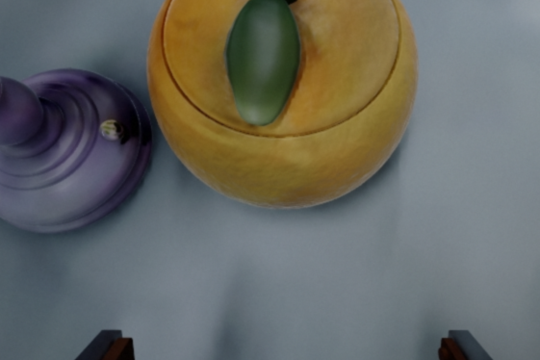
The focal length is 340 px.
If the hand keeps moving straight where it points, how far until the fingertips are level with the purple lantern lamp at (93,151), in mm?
About 58 mm, forward only.
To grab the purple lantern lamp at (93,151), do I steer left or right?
The answer is left.
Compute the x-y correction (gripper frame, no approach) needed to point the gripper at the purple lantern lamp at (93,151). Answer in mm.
It's 78 mm left and 40 mm up in the gripper's frame.
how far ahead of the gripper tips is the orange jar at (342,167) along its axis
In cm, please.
2.3 cm or so.
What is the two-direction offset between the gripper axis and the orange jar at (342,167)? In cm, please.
It's 1.7 cm right and 4.1 cm up.
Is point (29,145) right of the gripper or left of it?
Left for point (29,145).
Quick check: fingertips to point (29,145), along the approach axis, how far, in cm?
That'd be 4.8 cm.
